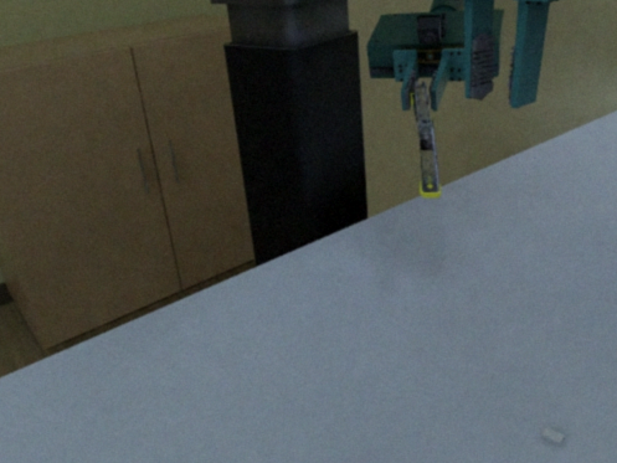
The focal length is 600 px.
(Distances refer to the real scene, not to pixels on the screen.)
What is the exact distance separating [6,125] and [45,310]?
546mm

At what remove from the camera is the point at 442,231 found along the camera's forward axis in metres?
0.76

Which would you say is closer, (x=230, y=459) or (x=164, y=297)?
(x=230, y=459)

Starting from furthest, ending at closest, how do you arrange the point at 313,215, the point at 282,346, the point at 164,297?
the point at 164,297 > the point at 313,215 > the point at 282,346

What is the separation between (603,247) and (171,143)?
53.54 inches

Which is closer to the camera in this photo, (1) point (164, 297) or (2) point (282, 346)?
(2) point (282, 346)

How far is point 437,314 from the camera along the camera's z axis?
0.60m

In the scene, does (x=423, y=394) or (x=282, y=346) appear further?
(x=282, y=346)

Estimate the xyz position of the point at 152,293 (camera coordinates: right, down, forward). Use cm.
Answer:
(-50.3, 19.8, 194.5)

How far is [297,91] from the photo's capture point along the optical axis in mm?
748

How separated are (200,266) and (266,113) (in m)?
1.29

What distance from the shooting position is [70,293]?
177.6cm

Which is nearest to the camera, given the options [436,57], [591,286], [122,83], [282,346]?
[282,346]

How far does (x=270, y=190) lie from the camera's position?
85.6cm

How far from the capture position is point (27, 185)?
1603 millimetres

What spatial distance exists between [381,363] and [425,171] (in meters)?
0.18

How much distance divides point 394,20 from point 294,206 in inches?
11.02

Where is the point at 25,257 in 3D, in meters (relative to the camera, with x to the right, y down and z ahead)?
(-0.780, 0.070, 1.662)

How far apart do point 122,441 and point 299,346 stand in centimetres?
17.6

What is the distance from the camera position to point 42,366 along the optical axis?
588mm

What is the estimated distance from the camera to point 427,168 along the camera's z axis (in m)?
0.52

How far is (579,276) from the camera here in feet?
2.10

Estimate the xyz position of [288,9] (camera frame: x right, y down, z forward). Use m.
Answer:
(-0.024, -0.270, 0.713)
